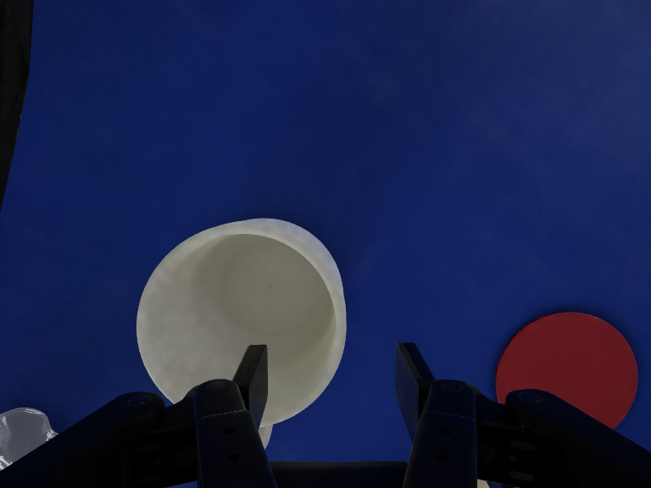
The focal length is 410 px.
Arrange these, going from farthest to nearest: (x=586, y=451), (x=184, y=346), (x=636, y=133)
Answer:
(x=636, y=133)
(x=184, y=346)
(x=586, y=451)

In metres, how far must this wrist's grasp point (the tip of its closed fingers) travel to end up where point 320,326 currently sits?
0.087

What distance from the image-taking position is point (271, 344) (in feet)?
0.833

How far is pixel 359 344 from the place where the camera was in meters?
0.266

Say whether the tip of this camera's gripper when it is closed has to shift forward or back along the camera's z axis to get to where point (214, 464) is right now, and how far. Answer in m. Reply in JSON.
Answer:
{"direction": "back", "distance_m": 0.088}

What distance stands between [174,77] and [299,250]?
157 millimetres

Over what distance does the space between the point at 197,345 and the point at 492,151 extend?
208 mm

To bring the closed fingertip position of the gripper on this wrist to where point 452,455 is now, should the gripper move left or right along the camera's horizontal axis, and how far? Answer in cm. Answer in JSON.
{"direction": "right", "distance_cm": 2.1}

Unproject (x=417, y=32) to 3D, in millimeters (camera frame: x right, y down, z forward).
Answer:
(56, -128, 249)

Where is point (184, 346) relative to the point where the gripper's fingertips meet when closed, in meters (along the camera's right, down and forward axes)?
(-0.074, 0.005, 0.048)

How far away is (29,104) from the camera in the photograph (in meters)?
0.255

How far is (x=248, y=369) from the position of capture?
130 mm

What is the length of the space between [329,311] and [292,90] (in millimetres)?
137

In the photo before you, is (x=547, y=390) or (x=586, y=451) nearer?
(x=586, y=451)

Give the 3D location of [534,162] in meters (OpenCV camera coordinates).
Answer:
(0.130, -0.051, 0.255)

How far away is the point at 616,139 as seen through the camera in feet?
0.832

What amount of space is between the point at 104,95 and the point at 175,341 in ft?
0.532

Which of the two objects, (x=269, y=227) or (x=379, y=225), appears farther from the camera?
(x=379, y=225)

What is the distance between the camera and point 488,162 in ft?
0.838

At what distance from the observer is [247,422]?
0.282 ft

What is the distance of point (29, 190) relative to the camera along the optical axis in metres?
0.260

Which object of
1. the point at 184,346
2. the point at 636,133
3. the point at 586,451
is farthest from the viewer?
the point at 636,133

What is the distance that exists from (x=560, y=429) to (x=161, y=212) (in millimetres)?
238

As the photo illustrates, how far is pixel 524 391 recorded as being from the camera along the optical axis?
0.355 feet

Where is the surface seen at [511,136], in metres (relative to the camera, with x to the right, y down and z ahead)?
(0.115, -0.066, 0.254)

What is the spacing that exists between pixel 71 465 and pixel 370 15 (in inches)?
10.19

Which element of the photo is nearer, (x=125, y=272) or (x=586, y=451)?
(x=586, y=451)
